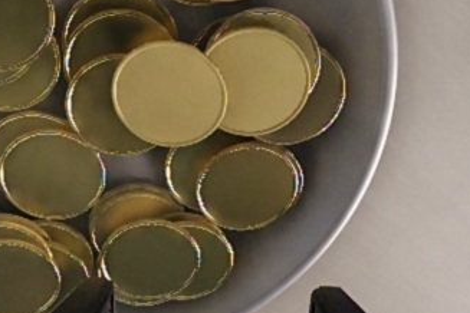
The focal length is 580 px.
**Question:** From the camera, how far is the gold coin located at (166, 94)?
**Answer:** 6.5 inches

**Question:** Could you tell me the width of the gold coin located at (166, 94)?
**Answer:** 1.3 inches

